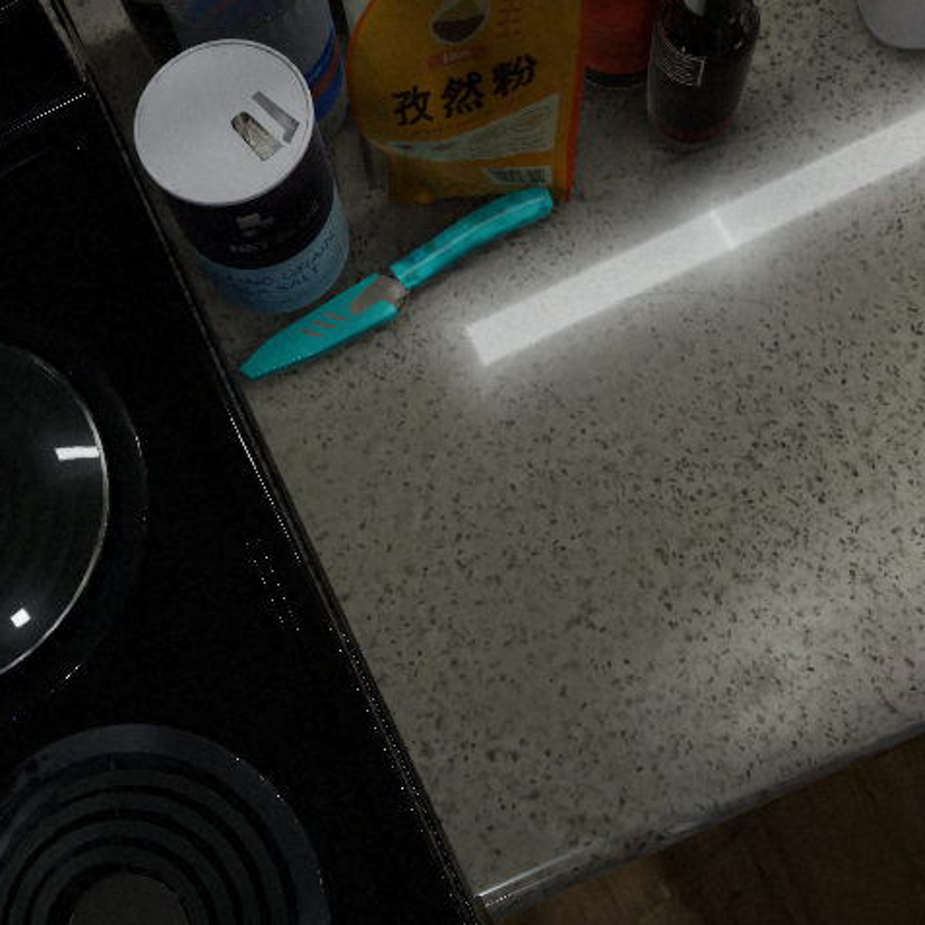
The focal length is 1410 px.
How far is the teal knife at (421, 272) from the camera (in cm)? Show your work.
True size ≈ 19.0 cm
Endpoints: (247, 380), (549, 194)
Size in the image = sqrt((549 - 247)^2 + (380 - 194)^2) = 355 px
Depth = focal length * true size / size in the image = 1410 * 19.0 / 355 = 75.5 cm
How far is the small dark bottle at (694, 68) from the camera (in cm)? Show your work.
True size ≈ 4.9 cm
Endpoints: (648, 68), (749, 68)
Size in the image = 749 - 648 = 101 px
Depth = focal length * true size / size in the image = 1410 * 4.9 / 101 = 68.4 cm
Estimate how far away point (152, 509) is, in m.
0.714
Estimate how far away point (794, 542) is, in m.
0.694
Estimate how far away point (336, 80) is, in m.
0.767
